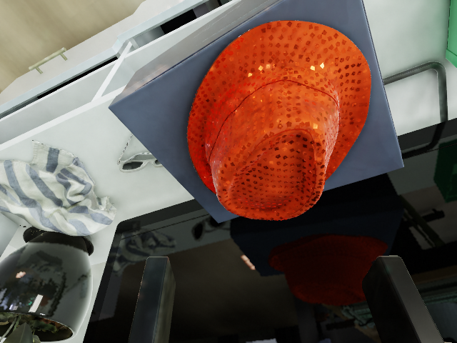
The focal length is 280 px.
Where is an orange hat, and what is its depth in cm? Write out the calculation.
Location: (306, 103)
Opposite edges: (221, 203), (330, 27)
Span in the image = √((330 - 221)² + (203 - 27)²) = 207 px
Actual span ≈ 21.9 cm
Depth = focal length · actual span / span in the image = 280 · 21.9 / 207 = 29.6 cm
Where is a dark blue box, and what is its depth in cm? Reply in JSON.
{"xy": [173, 59], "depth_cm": 35.3}
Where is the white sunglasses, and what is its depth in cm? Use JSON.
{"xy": [131, 165], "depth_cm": 56.7}
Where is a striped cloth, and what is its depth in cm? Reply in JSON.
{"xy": [64, 194], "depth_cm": 62.2}
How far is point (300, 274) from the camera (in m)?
0.425
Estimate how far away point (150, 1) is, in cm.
77.5
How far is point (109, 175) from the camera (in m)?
0.623
